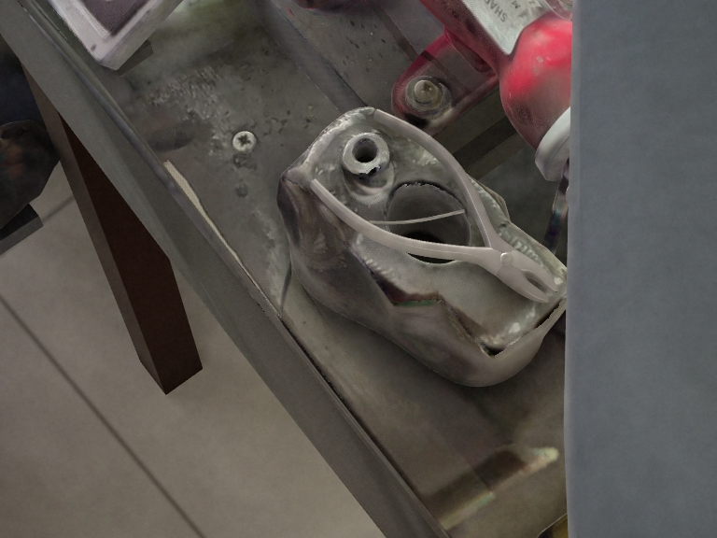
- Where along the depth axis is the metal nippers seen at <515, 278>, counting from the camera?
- 689 millimetres
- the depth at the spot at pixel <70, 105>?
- 886 millimetres
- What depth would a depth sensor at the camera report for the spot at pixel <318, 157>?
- 719 millimetres
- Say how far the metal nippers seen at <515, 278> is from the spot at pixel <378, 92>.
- 112 millimetres
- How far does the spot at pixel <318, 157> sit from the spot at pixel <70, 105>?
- 208 millimetres
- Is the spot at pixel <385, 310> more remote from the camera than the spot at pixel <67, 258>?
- No
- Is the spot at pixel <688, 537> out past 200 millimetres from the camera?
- Yes
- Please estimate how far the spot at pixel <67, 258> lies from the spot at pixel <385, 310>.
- 1028 millimetres
